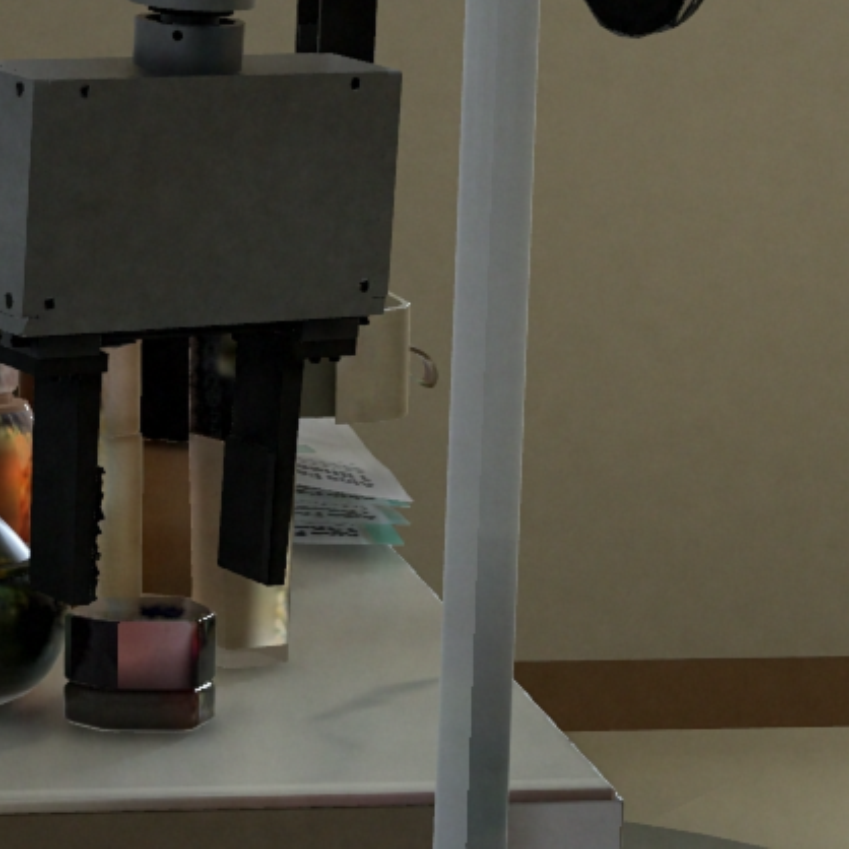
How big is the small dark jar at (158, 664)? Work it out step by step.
Actual size ≈ 5.0 cm
Endpoints: (65, 664), (215, 664)
Size in pixels = 215 - 65 = 150 px
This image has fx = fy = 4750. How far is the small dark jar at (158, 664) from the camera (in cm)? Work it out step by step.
Distance = focal length * actual size / size in pixels = 4750 * 5.0 / 150 = 158.3 cm
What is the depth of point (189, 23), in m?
1.544
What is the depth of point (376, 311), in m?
1.591
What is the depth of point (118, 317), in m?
1.531
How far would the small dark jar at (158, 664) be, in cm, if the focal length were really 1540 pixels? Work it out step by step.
Distance = focal length * actual size / size in pixels = 1540 * 5.0 / 150 = 51.3 cm
